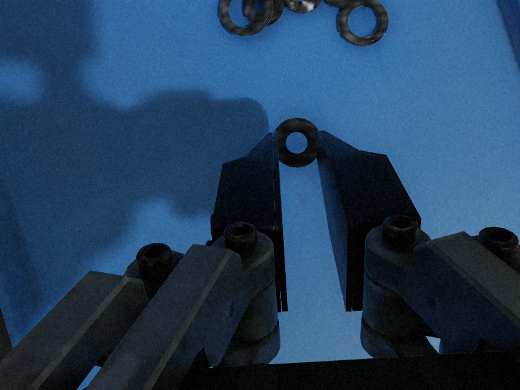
[request] What advance is still needed to bring the fingertips level with the dark ring located at (367, 40)?
[reply] 4.0 cm
[request] In the tool frame, what's the up/down move from the current aim to the dark ring located at (367, 40)?
[reply] Up by 2.1 cm
[request] For alignment with the dark ring located at (367, 40), what lateral step should the arm take?
[reply] Right by 2.7 cm
